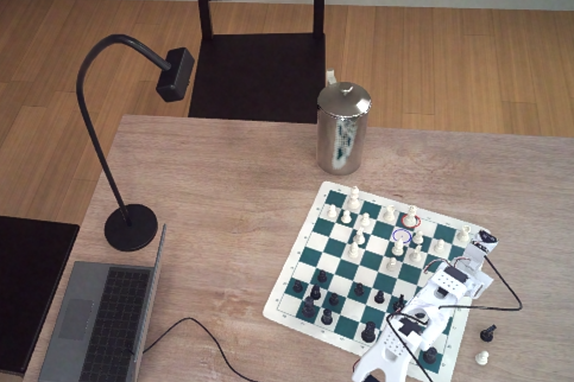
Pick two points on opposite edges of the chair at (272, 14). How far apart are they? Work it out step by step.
Actual size ≈ 41.4 cm
Opposite edges: (199, 14), (324, 15)
Size in pixels = sqrt((324 - 199)^2 + (15 - 14)^2) = 125 px
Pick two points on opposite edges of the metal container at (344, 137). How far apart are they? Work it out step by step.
Actual size ≈ 9.9 cm
Opposite edges: (317, 135), (364, 140)
Size in pixels = sqrt((364 - 317)^2 + (140 - 135)^2) = 47 px
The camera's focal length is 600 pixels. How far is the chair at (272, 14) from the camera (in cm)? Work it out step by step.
Depth = focal length * actual size / size in pixels = 600 * 41.4 / 125 = 198.7 cm
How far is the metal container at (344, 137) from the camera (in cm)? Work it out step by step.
Depth = focal length * actual size / size in pixels = 600 * 9.9 / 47 = 126.4 cm
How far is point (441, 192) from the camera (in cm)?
129.4
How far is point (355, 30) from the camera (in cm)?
272.5
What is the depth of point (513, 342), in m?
1.087
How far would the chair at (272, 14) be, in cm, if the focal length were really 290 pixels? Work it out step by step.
Depth = focal length * actual size / size in pixels = 290 * 41.4 / 125 = 96.0 cm
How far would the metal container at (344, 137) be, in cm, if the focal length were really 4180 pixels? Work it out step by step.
Depth = focal length * actual size / size in pixels = 4180 * 9.9 / 47 = 880.5 cm
